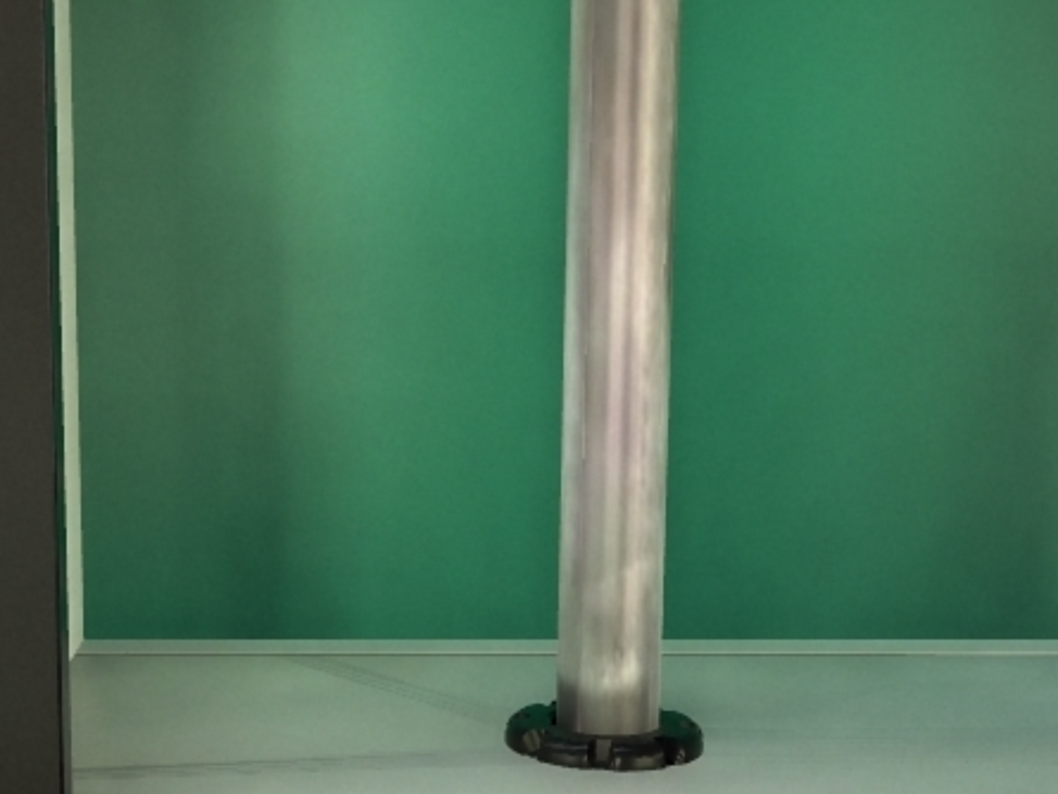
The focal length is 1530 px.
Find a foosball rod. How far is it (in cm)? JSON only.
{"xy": [621, 298], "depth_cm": 22.2}
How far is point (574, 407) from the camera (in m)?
0.228
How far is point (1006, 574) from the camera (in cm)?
31.1
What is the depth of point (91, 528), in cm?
31.2
